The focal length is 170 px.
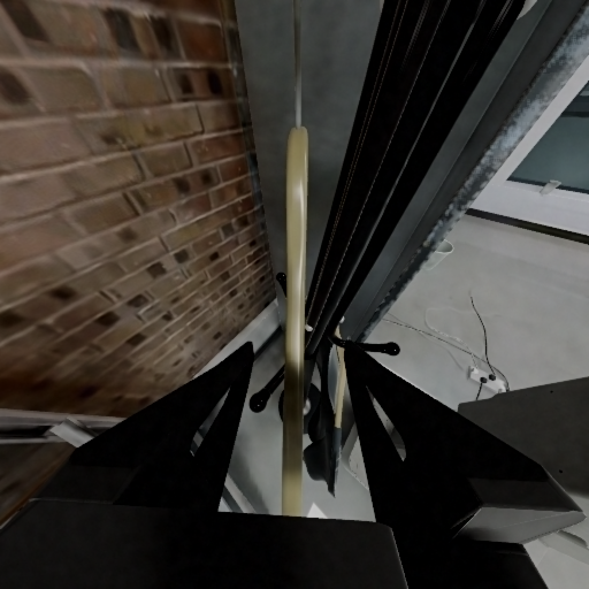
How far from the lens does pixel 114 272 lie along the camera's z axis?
1.468ft

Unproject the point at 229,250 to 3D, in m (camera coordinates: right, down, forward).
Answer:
(-0.266, -0.181, 0.707)

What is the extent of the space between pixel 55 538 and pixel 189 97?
660 mm

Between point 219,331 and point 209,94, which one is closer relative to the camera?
point 209,94

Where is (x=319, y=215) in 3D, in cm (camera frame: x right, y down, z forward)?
(7.5, -23.8, 52.1)

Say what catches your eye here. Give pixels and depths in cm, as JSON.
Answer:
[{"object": "empty light wooden hanger", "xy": [290, 402], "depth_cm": 10.1}, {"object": "white power strip", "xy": [489, 380], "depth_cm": 116.2}]

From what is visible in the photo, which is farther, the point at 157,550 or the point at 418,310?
the point at 418,310

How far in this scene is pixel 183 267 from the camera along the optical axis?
23.14 inches

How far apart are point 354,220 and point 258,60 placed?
52.9 centimetres

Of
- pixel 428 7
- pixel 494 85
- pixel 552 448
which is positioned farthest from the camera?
pixel 552 448

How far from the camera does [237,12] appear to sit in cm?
34.1

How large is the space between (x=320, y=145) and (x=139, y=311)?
691 mm

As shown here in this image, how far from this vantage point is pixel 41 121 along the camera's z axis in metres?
0.282

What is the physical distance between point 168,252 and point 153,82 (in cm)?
36.5

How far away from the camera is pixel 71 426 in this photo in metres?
0.430

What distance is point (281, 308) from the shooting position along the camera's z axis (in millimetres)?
1155

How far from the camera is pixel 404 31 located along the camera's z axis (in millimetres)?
66

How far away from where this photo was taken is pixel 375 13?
0.250m
